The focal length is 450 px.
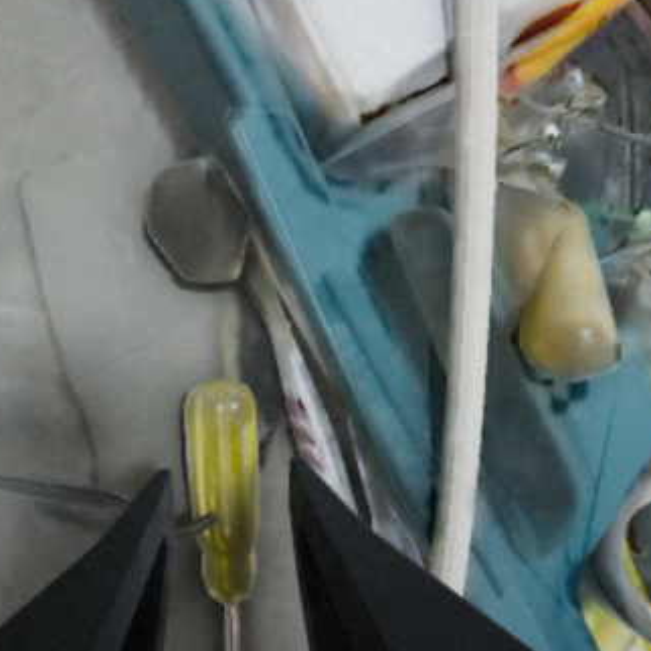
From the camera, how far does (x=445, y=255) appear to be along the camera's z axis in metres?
0.131

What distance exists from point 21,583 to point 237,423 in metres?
0.073

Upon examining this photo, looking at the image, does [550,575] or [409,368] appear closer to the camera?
[409,368]

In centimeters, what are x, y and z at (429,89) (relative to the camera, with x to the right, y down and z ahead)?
(1.9, -5.0, 10.3)

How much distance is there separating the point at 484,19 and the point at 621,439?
0.378 feet

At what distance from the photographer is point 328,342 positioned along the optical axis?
0.104 meters

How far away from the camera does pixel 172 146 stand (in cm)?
12.8

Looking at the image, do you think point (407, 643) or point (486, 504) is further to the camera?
point (486, 504)

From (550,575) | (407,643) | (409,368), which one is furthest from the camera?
(550,575)

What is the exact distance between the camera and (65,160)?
112 millimetres

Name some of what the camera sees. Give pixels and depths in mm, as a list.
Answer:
- yellow screwdriver (233,498): 118 mm

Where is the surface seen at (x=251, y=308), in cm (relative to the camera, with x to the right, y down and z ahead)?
(-2.6, -0.5, 14.0)

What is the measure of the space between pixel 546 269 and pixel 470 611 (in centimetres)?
9.6

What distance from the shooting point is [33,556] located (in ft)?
0.351

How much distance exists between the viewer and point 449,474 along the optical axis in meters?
0.111

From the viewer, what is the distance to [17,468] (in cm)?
10.5

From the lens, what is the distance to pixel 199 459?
0.117 metres

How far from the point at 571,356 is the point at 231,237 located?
8.7 centimetres
